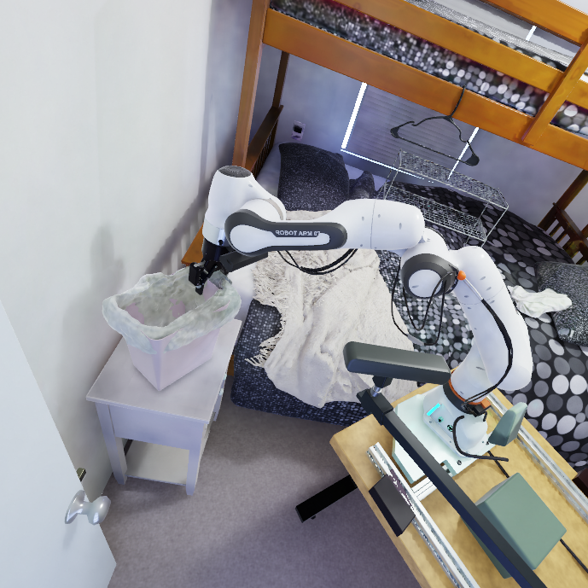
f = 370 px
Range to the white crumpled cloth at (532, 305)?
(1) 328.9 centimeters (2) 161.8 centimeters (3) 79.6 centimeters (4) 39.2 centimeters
(2) 161.8 centimeters
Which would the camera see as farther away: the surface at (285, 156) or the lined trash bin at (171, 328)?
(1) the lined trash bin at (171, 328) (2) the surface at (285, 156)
(2) the surface at (285, 156)
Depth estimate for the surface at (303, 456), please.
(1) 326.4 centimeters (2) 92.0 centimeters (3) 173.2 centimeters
(3) 173.2 centimeters
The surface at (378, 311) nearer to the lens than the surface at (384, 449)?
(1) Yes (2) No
(2) No
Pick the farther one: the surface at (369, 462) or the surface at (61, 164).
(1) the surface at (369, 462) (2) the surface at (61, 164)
(1) the surface at (369, 462)
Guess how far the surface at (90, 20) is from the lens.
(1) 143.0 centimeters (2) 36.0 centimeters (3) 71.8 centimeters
(3) 71.8 centimeters
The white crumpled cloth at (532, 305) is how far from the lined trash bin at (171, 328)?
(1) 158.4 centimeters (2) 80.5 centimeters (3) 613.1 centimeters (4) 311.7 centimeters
(1) 158.4 centimeters
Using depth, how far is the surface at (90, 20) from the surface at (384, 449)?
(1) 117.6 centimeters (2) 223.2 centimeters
(1) 117.6 centimeters
